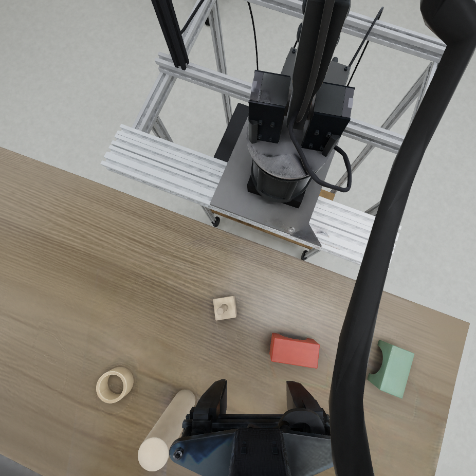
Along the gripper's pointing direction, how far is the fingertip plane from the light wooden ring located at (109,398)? ~103 mm
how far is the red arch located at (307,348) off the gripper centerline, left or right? Right by 67 mm
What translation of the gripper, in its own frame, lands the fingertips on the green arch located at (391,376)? Right by 175 mm, down by 21 mm and forward by 86 mm
